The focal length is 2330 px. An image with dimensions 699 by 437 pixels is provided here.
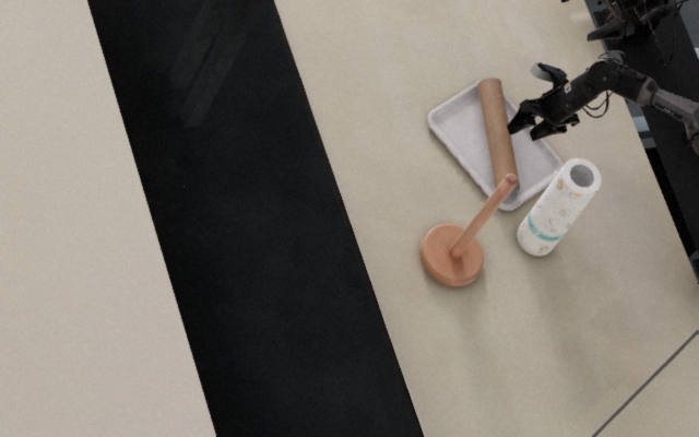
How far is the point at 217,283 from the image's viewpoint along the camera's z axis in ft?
17.245

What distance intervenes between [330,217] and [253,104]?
33.4 centimetres

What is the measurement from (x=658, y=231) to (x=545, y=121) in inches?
13.13

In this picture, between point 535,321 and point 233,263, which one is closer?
point 535,321

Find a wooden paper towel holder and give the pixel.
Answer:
(447,261)

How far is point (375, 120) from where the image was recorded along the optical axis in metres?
4.674

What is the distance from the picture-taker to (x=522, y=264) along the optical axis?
4624 millimetres

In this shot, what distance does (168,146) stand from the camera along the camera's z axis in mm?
5384

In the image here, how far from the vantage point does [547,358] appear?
178.71 inches

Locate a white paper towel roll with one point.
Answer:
(568,187)

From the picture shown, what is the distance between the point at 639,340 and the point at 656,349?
0.039 meters

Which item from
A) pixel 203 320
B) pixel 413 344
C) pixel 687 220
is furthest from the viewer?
pixel 203 320

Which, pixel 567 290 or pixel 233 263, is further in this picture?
pixel 233 263

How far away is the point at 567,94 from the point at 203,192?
1107mm

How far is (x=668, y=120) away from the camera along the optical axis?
4.876 metres

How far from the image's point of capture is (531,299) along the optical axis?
4.592 metres

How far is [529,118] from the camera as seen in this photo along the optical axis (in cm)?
459.6

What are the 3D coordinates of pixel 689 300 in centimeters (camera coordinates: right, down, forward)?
(68.8, 16.7, 471.2)

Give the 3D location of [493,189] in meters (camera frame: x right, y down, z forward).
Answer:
(0.288, -0.058, 4.683)
